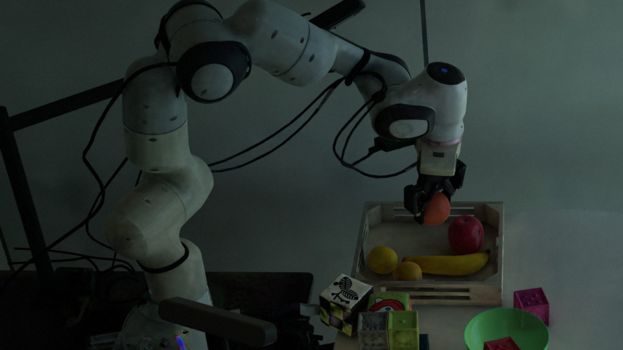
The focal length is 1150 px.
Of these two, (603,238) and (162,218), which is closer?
(162,218)

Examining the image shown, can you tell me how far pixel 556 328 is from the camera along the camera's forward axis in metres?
2.191

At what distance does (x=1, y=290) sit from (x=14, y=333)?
0.709 feet

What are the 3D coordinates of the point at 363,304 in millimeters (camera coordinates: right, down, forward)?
(101, 250, 2221)

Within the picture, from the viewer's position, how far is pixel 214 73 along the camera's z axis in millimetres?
1815

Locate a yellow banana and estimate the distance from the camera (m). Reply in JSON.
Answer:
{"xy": [428, 262], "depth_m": 2.341}

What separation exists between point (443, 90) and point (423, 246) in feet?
1.672

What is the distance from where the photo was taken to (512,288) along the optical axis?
7.554 feet

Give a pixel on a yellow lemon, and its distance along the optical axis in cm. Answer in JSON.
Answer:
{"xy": [386, 258], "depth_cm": 234.7}

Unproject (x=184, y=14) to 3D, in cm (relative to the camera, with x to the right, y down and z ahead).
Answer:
(-21.0, -26.6, 189.8)

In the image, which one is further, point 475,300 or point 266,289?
point 266,289

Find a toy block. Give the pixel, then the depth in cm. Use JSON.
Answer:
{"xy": [403, 327], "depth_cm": 208.2}

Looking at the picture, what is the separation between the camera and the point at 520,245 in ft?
7.932

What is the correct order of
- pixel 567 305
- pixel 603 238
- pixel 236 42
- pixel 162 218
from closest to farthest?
pixel 236 42 → pixel 162 218 → pixel 567 305 → pixel 603 238

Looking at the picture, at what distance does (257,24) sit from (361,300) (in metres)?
0.625

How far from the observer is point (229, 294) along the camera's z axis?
2.452 meters

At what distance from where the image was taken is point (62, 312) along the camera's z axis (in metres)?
2.462

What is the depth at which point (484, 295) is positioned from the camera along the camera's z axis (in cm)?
225.5

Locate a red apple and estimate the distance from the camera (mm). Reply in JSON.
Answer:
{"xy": [467, 242], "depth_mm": 2366}

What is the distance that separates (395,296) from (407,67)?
43.8cm

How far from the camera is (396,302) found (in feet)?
7.159
